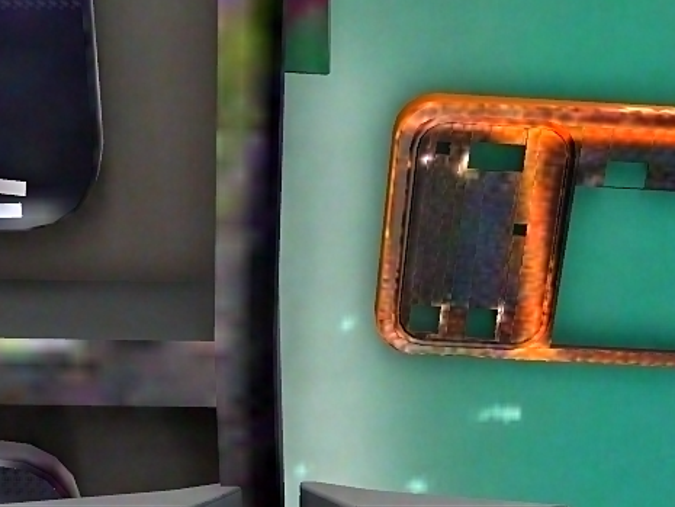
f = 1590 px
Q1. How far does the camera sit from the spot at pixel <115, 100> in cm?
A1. Approximately 18 cm.

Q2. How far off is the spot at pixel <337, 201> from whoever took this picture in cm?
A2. Approximately 46 cm.

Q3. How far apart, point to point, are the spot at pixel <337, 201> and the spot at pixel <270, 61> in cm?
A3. Approximately 30 cm.

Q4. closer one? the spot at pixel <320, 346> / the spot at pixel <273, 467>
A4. The spot at pixel <273, 467>.

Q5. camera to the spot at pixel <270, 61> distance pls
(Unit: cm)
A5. Approximately 16 cm.

